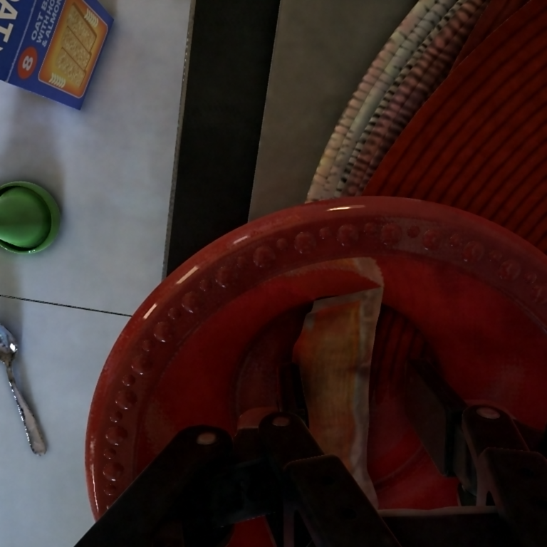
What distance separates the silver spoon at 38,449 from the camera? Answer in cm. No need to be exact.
Roughly 52 centimetres from the viewpoint.
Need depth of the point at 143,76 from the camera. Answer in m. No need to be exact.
Close to 0.45 metres.
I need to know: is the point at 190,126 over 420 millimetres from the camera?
no
